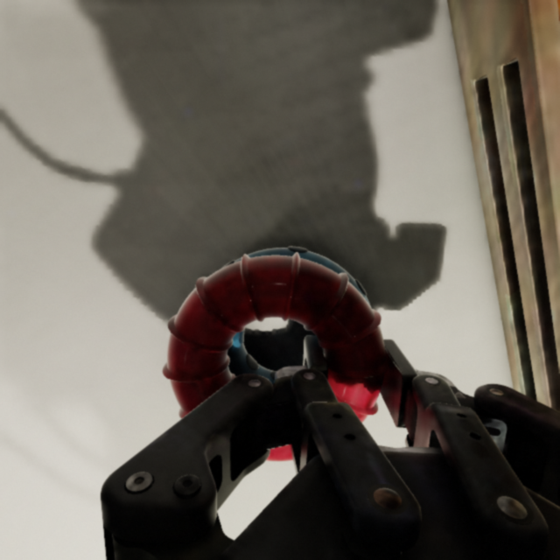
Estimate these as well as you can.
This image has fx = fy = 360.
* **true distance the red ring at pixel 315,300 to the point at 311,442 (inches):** 2.1
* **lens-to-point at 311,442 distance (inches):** 3.8
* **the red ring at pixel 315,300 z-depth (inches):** 5.4
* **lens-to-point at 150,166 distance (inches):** 7.3
